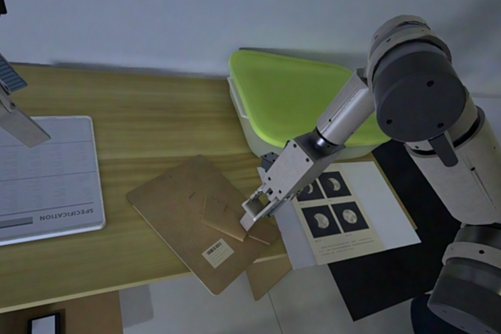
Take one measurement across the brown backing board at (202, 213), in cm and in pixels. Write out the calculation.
Physical size ≈ 21.3 cm
Endpoints: (165, 172), (249, 265)
Apparent size = √((249 − 165)² + (265 − 172)²) = 125 px
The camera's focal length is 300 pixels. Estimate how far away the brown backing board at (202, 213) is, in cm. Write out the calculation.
Distance from the camera = focal length × physical size / apparent size = 300 × 21.3 / 125 = 51.1 cm
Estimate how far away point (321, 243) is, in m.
0.528
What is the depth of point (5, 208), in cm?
40.1
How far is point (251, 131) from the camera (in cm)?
57.4
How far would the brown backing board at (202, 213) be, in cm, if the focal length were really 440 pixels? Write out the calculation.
Distance from the camera = focal length × physical size / apparent size = 440 × 21.3 / 125 = 75.0 cm
